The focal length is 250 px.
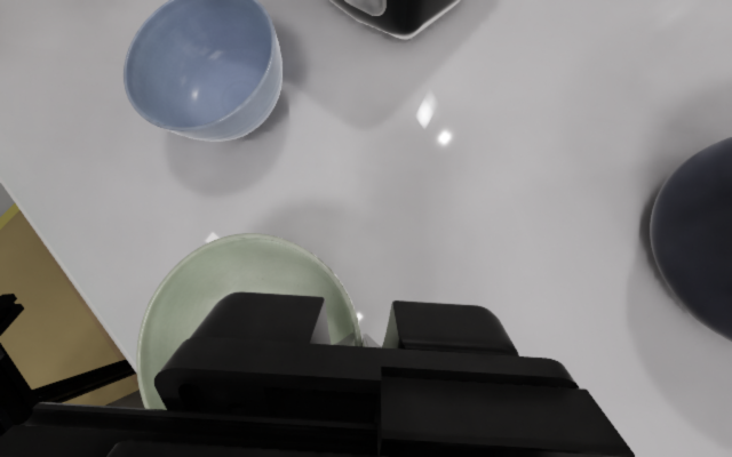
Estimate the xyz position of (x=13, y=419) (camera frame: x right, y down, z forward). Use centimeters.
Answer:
(-43.2, 23.5, 31.2)

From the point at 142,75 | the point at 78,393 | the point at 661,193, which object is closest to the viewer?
the point at 661,193

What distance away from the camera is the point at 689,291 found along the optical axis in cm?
16.8

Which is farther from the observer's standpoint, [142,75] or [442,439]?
[142,75]

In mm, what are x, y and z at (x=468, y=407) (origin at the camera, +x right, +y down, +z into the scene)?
(13, 23, 33)

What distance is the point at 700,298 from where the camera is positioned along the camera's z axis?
0.537 ft

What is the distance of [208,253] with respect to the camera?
0.508 ft

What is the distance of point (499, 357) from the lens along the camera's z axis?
3.8 cm

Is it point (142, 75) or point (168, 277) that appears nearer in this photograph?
point (168, 277)

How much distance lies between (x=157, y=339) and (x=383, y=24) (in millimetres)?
297

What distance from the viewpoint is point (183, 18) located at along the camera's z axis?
23.0 centimetres

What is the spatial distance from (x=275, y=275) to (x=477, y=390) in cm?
17.8

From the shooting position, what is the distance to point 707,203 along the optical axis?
0.154 metres

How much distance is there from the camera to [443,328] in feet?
0.142

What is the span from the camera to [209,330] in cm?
4.0

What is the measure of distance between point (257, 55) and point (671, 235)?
36.8 cm

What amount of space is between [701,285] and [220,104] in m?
0.405
